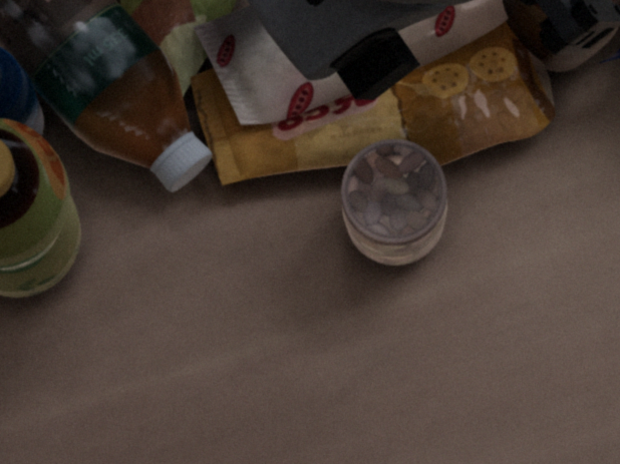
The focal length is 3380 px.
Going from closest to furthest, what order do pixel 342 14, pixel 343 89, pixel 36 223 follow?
pixel 342 14
pixel 36 223
pixel 343 89

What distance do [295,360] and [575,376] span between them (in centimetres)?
14.4

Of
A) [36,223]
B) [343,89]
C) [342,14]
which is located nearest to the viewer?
[342,14]

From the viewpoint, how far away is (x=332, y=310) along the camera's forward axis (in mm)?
1739

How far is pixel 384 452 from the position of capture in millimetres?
1725

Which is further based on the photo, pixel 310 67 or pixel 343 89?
pixel 343 89

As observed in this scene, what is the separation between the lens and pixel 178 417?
1730 millimetres

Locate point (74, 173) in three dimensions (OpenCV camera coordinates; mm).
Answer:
(-122, -30, 1755)

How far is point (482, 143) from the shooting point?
173.0 centimetres

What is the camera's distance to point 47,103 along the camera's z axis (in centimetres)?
176.2

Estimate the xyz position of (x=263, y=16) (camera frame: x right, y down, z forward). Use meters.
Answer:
(-0.019, -0.088, 1.383)

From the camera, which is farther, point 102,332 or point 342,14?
point 102,332

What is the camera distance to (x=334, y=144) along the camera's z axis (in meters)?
1.723

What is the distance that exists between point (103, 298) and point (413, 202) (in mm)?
179

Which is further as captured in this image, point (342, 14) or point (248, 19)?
point (248, 19)

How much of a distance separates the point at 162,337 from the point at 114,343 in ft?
0.080

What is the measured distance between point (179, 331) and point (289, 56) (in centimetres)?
38.2

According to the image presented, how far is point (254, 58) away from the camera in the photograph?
1723 mm

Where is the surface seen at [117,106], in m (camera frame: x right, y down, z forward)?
(-0.097, -0.063, 1.700)

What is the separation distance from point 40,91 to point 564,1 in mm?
380

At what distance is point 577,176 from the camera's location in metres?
1.751

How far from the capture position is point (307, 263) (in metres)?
1.744

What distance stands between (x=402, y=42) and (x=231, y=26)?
0.330m
